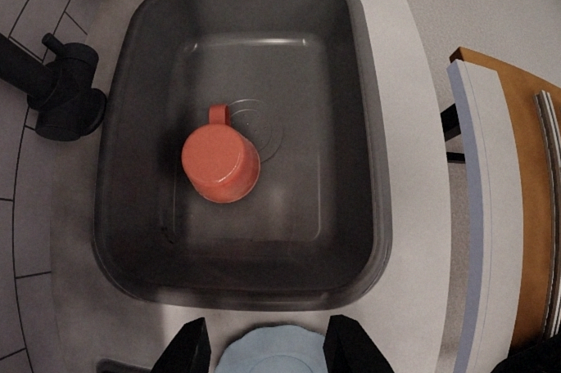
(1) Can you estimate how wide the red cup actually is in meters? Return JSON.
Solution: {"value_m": 0.049}
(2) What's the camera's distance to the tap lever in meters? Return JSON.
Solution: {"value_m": 0.117}
